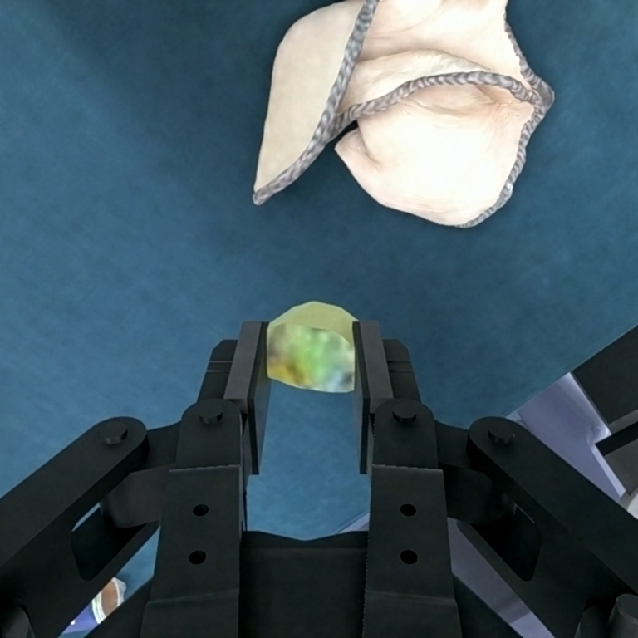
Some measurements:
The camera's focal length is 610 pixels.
Lining my fingers up with the cream cloth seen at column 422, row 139 takes a sideways move of five centimetres right.
In the pointing direction, the distance still to close between the jaws and the cream cloth is fourteen centimetres.
